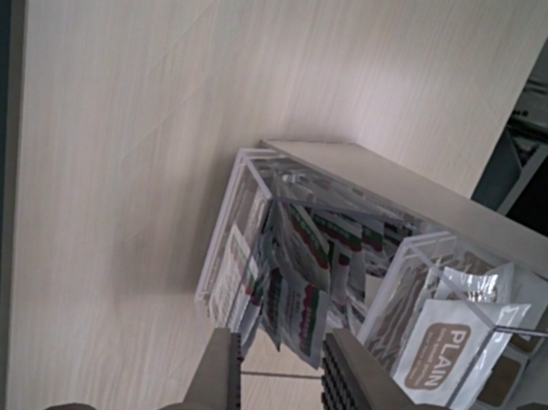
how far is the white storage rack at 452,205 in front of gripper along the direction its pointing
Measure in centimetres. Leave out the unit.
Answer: 21.6
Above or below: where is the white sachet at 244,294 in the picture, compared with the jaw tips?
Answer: above
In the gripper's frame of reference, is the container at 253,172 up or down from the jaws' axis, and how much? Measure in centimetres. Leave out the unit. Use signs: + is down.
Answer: -5.2
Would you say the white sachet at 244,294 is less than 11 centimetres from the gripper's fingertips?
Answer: no
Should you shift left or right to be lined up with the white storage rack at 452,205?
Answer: right
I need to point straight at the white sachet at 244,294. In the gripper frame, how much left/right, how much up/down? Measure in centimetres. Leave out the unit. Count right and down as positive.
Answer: -1.0, 1.6
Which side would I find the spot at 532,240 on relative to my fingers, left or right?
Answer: right
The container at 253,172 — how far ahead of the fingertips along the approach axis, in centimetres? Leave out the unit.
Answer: 17.2
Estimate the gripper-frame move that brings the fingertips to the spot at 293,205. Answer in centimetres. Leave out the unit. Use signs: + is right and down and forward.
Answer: 1.9, -3.2, 17.2
